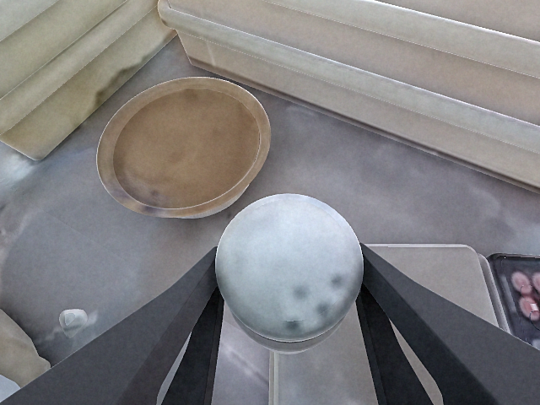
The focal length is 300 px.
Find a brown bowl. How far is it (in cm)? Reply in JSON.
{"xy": [260, 116], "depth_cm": 27.4}
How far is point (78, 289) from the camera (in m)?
0.268
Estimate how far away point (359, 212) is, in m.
0.289
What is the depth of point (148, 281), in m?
0.268
